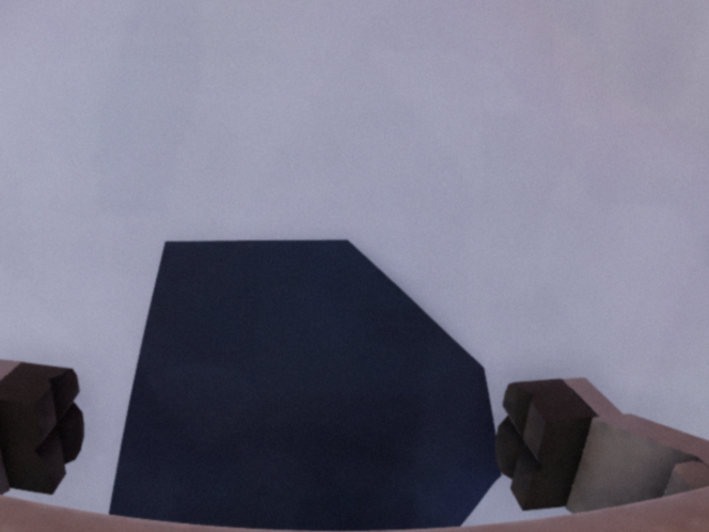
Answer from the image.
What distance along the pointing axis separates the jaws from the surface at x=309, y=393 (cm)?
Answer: I'd say 1.9 cm.
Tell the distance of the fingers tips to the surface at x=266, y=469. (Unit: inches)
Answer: Close to 1.3 in.
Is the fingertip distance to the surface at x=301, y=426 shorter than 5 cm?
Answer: Yes.
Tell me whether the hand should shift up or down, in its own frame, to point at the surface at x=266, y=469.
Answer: It's down in the gripper's frame.
